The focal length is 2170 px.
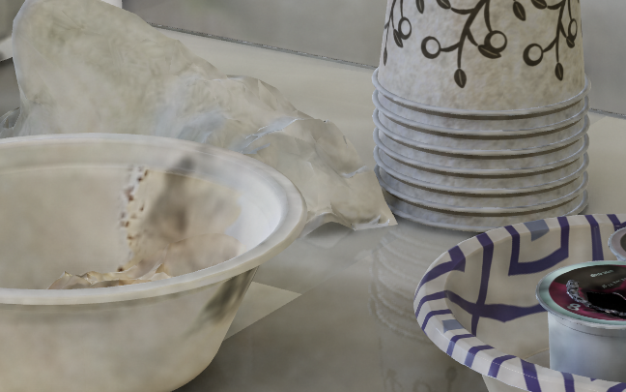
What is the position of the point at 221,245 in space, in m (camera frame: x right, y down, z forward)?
(-0.032, 0.017, 0.760)

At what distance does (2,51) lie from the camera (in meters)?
1.062

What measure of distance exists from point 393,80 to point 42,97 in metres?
0.144

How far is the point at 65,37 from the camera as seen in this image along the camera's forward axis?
34.00 inches

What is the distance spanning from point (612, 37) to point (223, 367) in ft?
1.068

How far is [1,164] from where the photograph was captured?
2.556ft

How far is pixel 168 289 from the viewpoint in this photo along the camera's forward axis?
0.657 metres

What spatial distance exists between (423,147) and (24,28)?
0.541 feet

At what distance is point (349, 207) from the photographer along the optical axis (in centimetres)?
85.9

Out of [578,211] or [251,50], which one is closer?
[578,211]

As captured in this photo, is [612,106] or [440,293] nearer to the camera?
[440,293]

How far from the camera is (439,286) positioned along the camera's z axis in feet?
2.308

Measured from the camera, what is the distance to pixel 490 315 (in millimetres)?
729

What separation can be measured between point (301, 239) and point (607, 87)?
212 millimetres

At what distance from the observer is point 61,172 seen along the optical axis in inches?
30.87

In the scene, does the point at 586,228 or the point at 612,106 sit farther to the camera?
the point at 612,106

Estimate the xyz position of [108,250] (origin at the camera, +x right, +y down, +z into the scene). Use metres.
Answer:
(-0.074, 0.019, 0.783)
